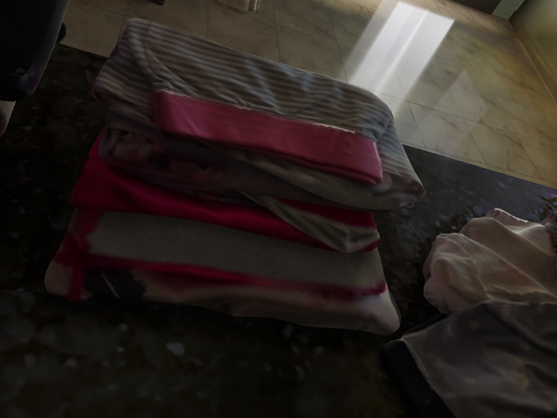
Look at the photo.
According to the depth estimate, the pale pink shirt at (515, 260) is 40.7 centimeters from the camera.
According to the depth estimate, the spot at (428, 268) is 39.2 centimeters from the camera.
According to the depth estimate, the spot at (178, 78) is 33.0 centimeters from the camera.
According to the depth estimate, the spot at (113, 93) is 30.1 centimeters from the camera.
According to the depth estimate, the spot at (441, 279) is 38.0 centimeters from the camera.
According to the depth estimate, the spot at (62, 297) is 28.0 centimeters from the camera.
